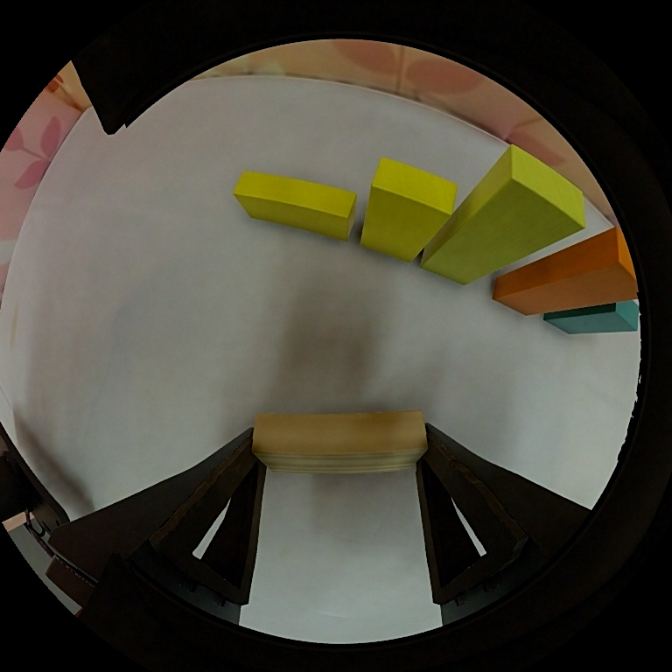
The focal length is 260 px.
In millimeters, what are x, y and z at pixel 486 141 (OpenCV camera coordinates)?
(113, -146, 137)

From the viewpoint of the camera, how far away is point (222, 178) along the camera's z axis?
0.140 meters

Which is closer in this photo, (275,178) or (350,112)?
(275,178)

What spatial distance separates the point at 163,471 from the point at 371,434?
0.501ft

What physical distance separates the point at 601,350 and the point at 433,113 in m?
0.223

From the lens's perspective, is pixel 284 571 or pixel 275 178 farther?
pixel 284 571

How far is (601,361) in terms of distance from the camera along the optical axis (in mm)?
131

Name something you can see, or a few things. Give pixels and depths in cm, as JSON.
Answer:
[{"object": "striped wooden block", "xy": [349, 450], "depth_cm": 7.9}, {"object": "orange block", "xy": [573, 270], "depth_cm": 6.9}, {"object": "long yellow block", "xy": [462, 254], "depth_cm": 9.9}, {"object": "short yellow block", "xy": [395, 217], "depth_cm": 9.3}]

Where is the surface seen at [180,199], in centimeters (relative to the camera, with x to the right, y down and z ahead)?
(-10.5, -9.3, 14.0)

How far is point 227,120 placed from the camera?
0.463 ft

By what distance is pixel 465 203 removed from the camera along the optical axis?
80 millimetres

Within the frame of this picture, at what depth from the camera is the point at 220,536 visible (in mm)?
65

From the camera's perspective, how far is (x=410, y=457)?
3.31 inches

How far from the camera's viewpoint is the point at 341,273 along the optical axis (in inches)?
5.38

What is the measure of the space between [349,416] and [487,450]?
10.8 cm

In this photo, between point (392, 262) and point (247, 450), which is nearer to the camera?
point (247, 450)

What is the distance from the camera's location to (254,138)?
0.460 ft

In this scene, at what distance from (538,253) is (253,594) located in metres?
0.334
